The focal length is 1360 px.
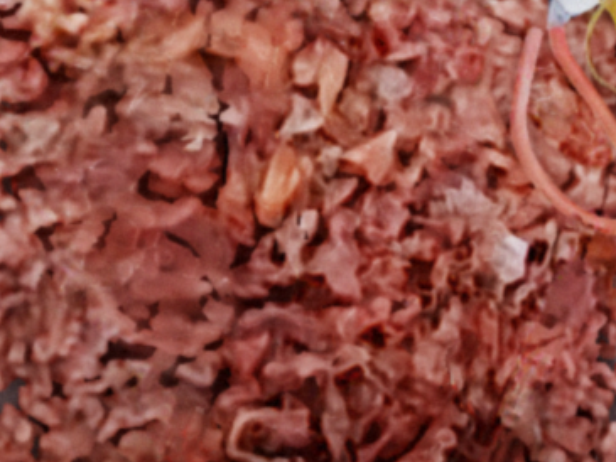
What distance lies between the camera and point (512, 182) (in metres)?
0.615

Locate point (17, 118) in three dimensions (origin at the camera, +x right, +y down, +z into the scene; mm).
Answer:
(-123, -48, 593)

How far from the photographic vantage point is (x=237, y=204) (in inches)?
22.61

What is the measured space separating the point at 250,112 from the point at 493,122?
0.383 feet

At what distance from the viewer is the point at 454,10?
0.620 meters

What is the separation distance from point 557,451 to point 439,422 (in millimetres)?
68

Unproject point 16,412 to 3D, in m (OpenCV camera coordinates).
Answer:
(-0.124, 0.078, 0.594)

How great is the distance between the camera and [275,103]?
58.0 centimetres

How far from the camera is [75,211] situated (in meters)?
0.583

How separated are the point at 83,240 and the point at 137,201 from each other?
0.092 ft

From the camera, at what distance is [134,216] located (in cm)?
57.7

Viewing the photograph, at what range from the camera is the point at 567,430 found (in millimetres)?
617

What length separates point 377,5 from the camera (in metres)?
0.606

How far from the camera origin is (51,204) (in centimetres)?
58.9

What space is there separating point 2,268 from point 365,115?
6.70 inches

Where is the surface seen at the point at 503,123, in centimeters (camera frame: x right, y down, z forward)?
(8.9, -4.9, 61.8)

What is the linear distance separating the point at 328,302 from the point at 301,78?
0.097 metres
